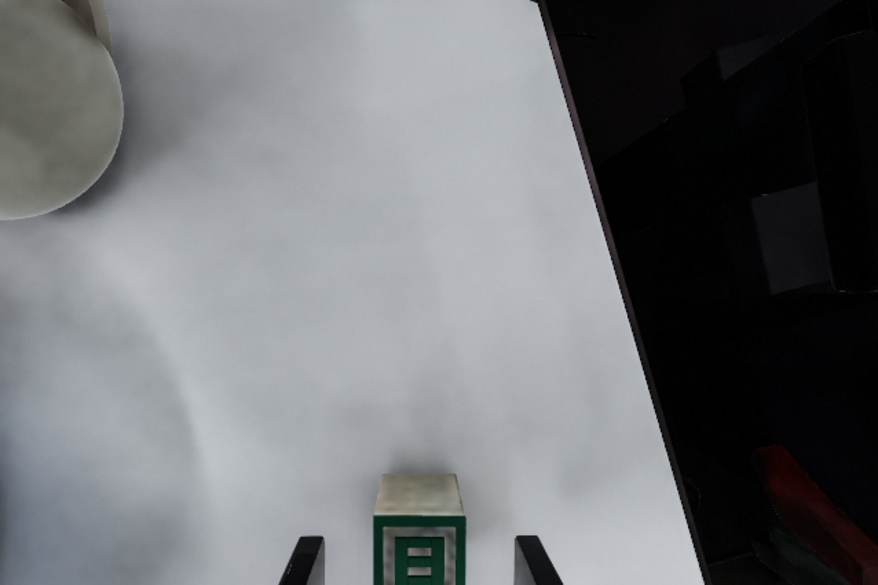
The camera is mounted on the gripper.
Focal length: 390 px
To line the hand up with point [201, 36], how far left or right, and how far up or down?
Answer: left 0.079 m, up 0.173 m
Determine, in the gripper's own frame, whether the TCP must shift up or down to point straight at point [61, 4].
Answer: up
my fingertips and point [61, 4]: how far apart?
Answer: approx. 0.203 m
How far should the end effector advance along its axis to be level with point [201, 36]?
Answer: approx. 0.030 m
